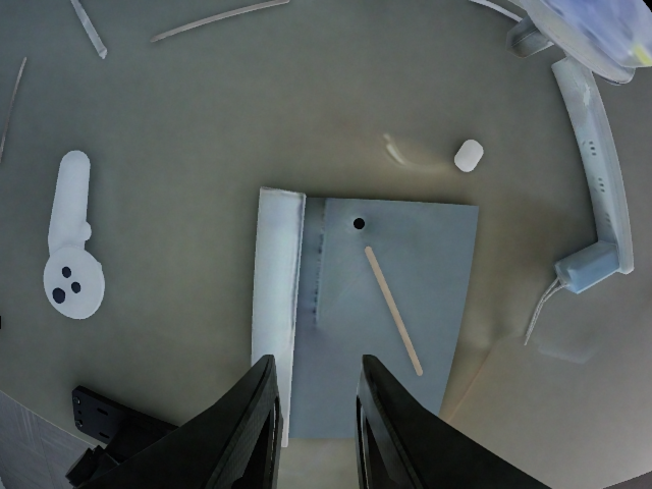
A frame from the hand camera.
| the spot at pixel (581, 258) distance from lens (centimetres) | 28.8 |
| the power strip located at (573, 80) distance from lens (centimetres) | 25.5 |
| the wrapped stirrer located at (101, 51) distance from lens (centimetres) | 24.9 |
